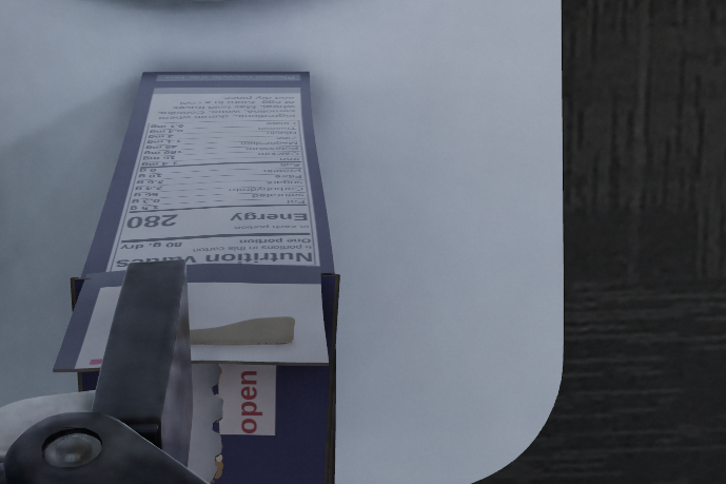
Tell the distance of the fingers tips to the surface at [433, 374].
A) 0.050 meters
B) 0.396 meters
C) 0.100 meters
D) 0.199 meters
D
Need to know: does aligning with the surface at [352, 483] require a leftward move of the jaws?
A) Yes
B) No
A
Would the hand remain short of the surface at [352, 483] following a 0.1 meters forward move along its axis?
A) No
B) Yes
B
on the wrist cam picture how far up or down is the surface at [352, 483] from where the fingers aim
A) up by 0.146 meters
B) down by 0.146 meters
B
